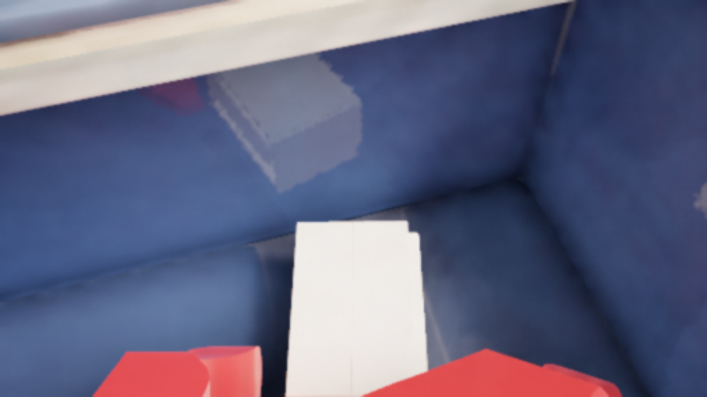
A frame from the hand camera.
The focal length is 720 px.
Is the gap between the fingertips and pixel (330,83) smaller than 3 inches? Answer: yep
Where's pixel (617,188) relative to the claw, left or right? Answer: right
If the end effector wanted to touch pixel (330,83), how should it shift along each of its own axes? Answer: left: 0.1 inches, up: 1.7 inches, forward: 0.4 inches
